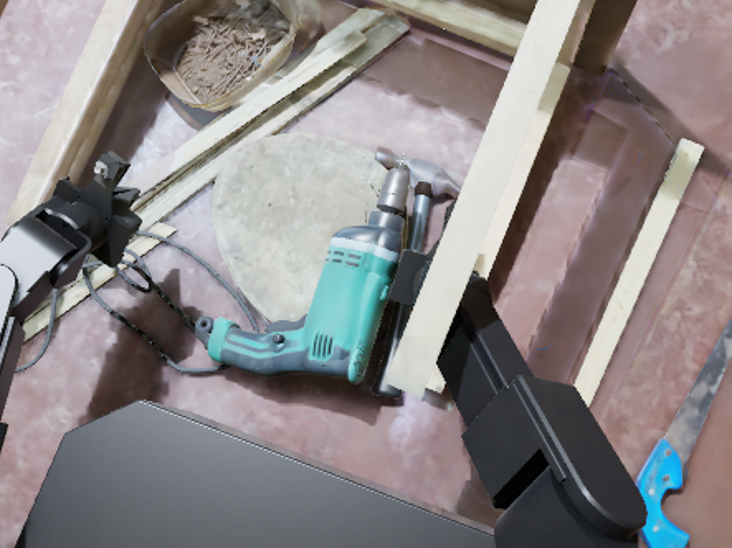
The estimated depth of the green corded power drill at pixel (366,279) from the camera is 4 feet.
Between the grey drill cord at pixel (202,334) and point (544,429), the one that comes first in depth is point (544,429).
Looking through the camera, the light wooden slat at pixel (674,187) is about 4 feet away.
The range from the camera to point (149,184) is 4 feet.
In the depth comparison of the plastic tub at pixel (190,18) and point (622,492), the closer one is point (622,492).
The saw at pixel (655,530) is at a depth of 4 feet.
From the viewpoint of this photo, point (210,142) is 4 feet away.
